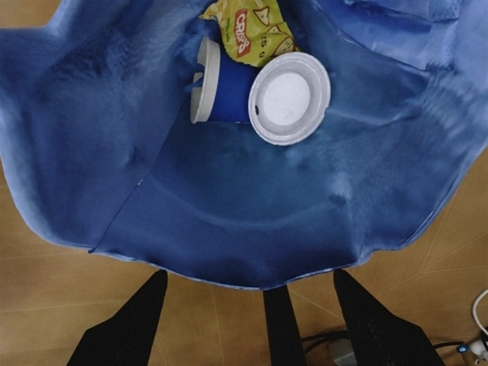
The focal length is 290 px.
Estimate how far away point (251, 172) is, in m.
0.315
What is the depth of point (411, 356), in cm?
7.4
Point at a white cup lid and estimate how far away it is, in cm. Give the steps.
Pixel: (292, 109)
Edge pixels: (271, 143), (306, 53)
Apparent size = √((306 − 271)² + (143 − 53)²) = 97 px
Real size ≈ 9.2 cm
Depth = focal length × real size / apparent size = 290 × 9.2 / 97 = 27.5 cm
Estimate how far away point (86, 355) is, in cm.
7.6
